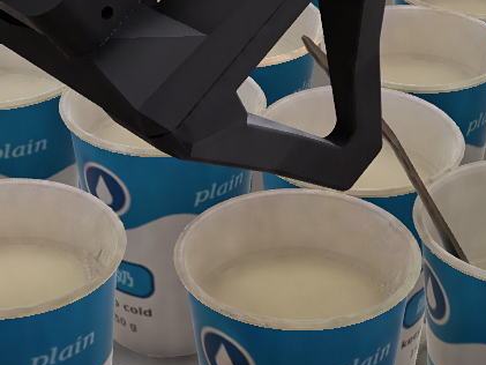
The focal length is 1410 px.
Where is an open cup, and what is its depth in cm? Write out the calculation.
Location: (266, 304)
Opposite edges: (191, 320), (402, 320)
Size in the image = 402 - 191 = 211 px
Real size ≈ 6.0 cm
Distance from the camera = focal length × real size / size in the image = 1410 × 6.0 / 211 = 40.1 cm
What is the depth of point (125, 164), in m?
0.461
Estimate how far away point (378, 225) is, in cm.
42.6
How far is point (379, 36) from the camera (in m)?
0.298
